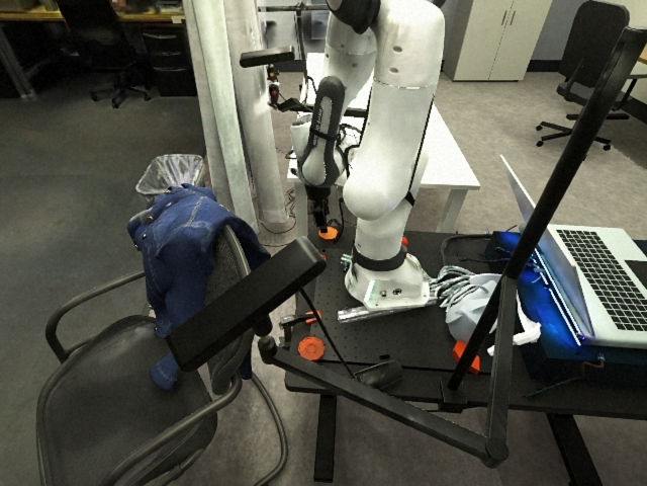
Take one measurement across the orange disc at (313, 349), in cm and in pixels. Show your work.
Real size ~ 6.2 cm
Edge pixels: (298, 349), (324, 349)
Size in the image = 324 - 298 = 26 px
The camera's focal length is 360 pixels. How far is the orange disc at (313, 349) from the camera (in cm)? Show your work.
Distance from the camera = focal length * real size / size in the image = 360 * 6.2 / 26 = 85.8 cm
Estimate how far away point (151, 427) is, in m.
1.004
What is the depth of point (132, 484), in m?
0.866
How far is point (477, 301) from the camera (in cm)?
83.4
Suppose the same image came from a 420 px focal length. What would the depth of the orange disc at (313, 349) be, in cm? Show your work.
Distance from the camera = focal length * real size / size in the image = 420 * 6.2 / 26 = 100.2 cm
